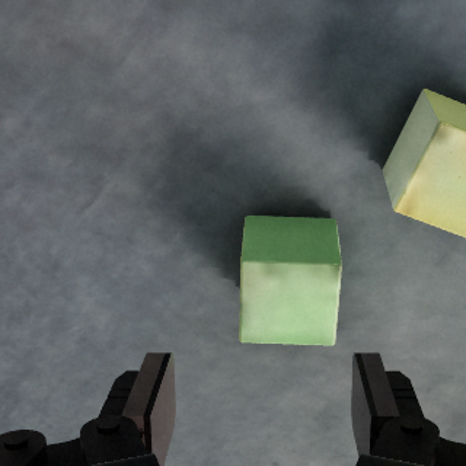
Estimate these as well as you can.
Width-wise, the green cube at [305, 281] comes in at 3.5 centimetres.
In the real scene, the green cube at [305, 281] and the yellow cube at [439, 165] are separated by 6.1 centimetres, point to point.
